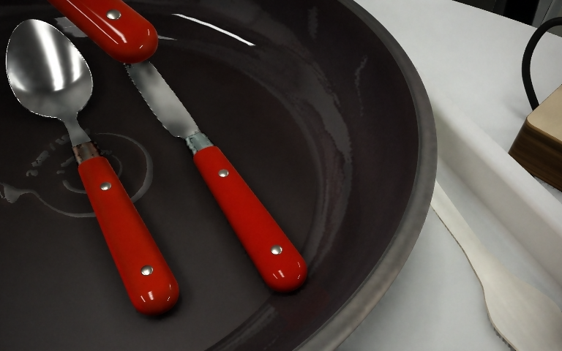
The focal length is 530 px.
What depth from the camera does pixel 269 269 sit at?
0.711 feet

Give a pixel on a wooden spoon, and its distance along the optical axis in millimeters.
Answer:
(525, 322), 222 millimeters

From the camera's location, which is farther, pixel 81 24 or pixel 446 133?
pixel 446 133

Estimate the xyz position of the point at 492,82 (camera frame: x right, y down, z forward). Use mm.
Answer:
(140, -61, 354)

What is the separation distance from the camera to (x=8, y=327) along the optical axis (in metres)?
0.20

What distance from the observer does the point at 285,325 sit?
205 millimetres

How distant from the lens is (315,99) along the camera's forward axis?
11.90 inches

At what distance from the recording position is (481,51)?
38.0 cm

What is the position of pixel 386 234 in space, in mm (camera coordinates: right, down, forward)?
(39, 22, 197)

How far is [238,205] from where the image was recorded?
9.38 inches

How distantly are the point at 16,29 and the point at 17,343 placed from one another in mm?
179

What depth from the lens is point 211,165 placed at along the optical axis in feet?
0.84

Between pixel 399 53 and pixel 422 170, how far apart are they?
80 mm

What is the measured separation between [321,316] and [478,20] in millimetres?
306

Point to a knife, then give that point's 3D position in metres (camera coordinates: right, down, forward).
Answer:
[241,205], at (-0.018, 0.013, 0.238)

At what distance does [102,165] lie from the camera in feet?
0.81

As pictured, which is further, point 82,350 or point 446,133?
point 446,133

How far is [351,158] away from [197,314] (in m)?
0.11

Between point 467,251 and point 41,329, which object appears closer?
point 41,329
